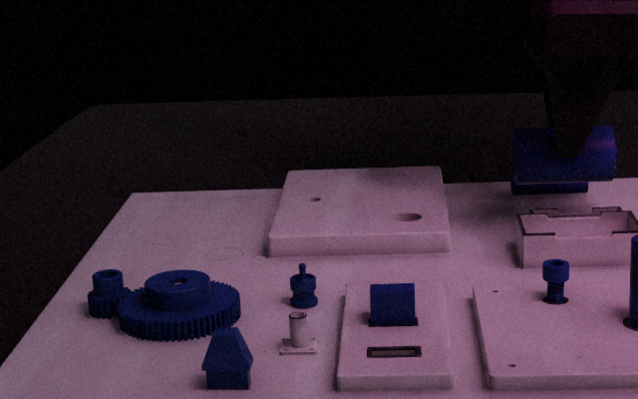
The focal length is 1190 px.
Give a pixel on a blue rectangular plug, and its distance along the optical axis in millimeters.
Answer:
(387,302), 561 millimeters

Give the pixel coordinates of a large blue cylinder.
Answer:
(533, 145)

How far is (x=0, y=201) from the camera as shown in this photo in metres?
0.86

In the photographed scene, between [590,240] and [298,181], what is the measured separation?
0.23 meters

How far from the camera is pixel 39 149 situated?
1.02 m

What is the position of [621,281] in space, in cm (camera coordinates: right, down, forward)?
(16.0, 4.3, 62.9)

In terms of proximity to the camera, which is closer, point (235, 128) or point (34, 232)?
point (34, 232)

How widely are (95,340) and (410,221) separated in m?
0.21

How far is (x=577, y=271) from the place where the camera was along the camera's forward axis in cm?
64.7

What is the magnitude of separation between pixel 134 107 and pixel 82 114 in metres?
0.05

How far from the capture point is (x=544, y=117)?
1043mm

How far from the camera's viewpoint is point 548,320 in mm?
561

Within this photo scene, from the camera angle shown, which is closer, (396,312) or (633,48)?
(396,312)

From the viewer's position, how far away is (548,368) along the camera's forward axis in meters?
0.51

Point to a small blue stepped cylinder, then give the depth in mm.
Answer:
[302, 291], 611 mm

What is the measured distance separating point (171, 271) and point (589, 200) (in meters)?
0.30

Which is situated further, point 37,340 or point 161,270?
point 161,270

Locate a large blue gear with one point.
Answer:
[169,316]

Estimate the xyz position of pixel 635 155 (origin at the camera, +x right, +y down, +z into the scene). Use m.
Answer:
(0.240, -0.034, 0.903)

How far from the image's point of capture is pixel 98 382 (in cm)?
53.8

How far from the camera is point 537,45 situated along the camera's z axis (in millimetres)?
612
